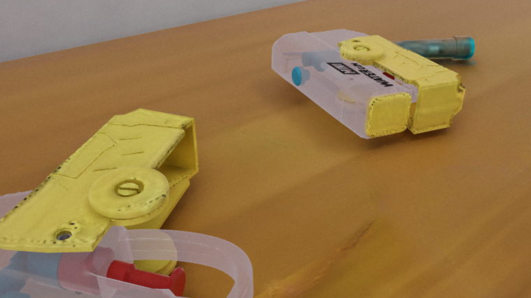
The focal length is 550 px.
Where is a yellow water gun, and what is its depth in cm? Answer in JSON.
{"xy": [336, 74], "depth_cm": 24.3}
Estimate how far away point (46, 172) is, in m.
0.21
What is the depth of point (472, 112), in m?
0.28
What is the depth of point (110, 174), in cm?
15.4
